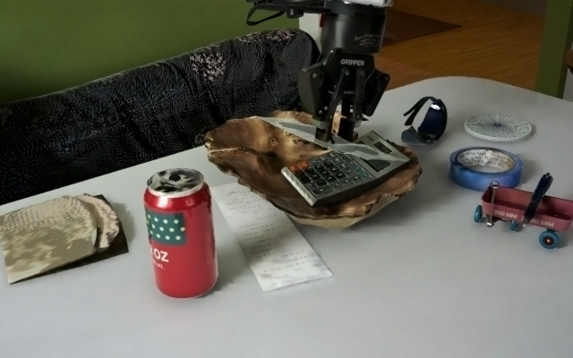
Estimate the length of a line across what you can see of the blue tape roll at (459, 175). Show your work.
Real span ≈ 9.3 cm
Edge pixels: (448, 164), (520, 173)
Span in the image = √((520 - 448)² + (173 - 164)²) = 73 px
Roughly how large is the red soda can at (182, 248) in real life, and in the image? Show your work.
Real span ≈ 13.2 cm
Edge pixels: (174, 168), (187, 298)
Span in the image = √((187 - 174)² + (298 - 168)²) = 131 px
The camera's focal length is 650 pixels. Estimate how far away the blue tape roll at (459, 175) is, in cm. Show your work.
Distance from the camera = focal length × real span / span in the image = 650 × 9.3 / 73 = 82.8 cm
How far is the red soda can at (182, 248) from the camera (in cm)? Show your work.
Distance from the camera = focal length × real span / span in the image = 650 × 13.2 / 131 = 65.5 cm
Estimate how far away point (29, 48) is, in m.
1.37
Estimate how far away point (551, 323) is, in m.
0.61
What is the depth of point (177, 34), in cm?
156.1
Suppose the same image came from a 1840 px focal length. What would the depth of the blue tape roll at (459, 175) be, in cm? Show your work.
Distance from the camera = focal length × real span / span in the image = 1840 × 9.3 / 73 = 234.4 cm
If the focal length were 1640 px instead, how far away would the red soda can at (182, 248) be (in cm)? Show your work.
Distance from the camera = focal length × real span / span in the image = 1640 × 13.2 / 131 = 165.3 cm
